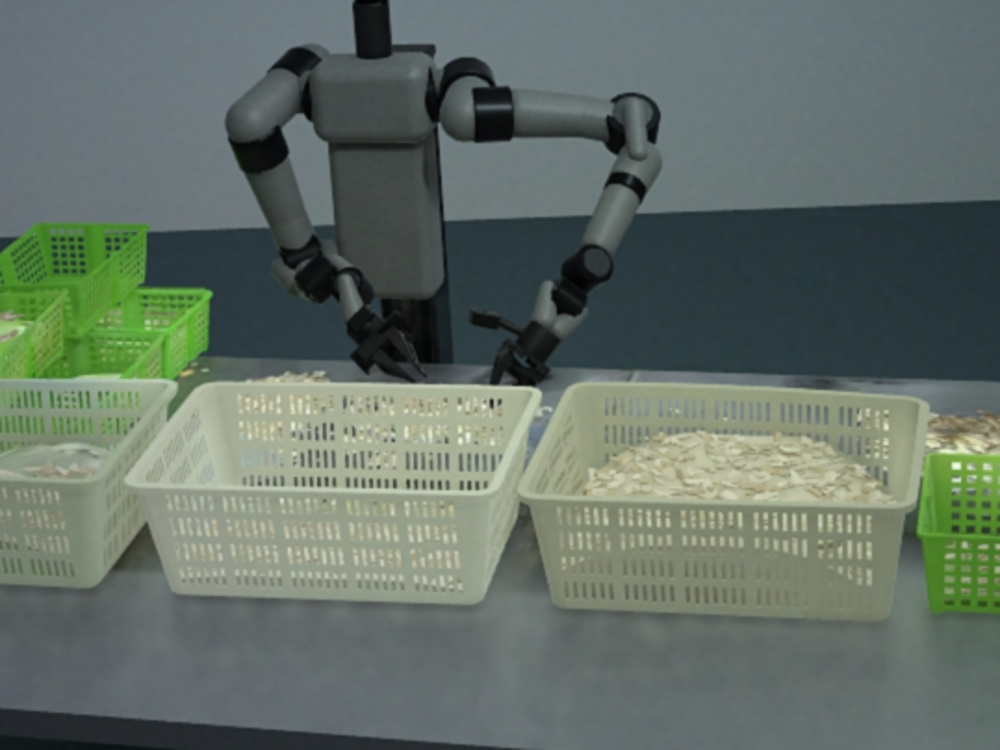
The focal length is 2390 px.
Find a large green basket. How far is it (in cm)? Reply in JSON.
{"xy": [930, 520], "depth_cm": 317.0}
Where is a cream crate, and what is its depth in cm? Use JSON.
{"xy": [553, 468], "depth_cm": 327.0}
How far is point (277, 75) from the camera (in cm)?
395.3
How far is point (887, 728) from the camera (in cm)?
285.1
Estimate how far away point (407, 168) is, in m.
3.946
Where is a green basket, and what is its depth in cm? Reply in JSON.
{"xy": [75, 368], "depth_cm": 408.5}
